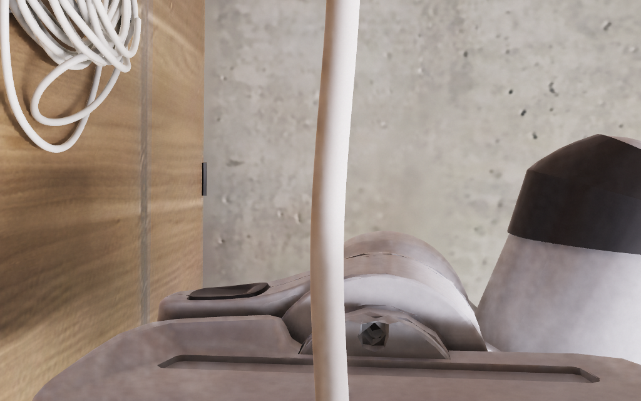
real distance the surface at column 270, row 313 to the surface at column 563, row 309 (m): 0.130
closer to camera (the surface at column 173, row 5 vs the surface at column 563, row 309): surface at column 563, row 309
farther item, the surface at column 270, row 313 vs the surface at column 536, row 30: surface at column 536, row 30
